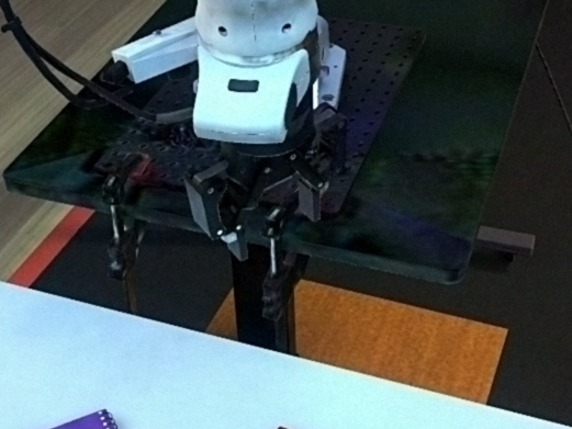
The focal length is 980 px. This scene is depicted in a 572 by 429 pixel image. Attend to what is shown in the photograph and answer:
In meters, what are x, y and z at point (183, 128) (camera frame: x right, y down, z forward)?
(-0.125, -0.105, 1.200)

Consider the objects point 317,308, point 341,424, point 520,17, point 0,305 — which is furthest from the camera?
point 317,308

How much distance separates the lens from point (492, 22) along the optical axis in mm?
1454

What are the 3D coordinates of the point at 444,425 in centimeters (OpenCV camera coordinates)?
(15.9, 21.2, 99.1)

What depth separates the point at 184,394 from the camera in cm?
103.3

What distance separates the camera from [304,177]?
2.626 ft

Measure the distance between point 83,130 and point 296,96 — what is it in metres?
0.628

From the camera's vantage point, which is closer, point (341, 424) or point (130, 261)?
point (341, 424)

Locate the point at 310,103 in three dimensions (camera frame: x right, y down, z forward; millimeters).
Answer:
(18, -83, 731)

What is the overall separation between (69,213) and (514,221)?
3.616 feet

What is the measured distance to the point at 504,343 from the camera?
6.799 feet

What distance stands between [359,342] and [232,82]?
1.481 m

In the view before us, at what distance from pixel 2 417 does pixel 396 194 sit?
0.491m

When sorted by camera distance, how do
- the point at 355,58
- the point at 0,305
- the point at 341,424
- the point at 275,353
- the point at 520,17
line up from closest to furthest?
the point at 341,424, the point at 275,353, the point at 0,305, the point at 355,58, the point at 520,17

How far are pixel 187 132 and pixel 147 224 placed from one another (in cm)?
127.3

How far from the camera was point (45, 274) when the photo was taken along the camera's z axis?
90.34 inches

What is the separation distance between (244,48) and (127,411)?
494mm

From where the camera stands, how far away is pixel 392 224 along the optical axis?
3.551 ft

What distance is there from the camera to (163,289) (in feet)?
7.357

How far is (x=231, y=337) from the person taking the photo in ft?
6.933

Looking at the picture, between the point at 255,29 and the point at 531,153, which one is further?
the point at 531,153

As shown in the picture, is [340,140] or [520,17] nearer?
[340,140]

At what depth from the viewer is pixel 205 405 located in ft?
3.347
